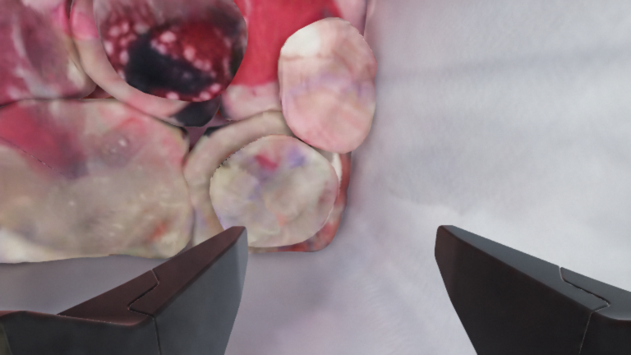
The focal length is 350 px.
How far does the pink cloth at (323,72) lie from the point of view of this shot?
0.322 m
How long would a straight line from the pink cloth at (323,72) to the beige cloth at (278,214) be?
0.137 m
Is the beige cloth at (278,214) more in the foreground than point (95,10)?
no
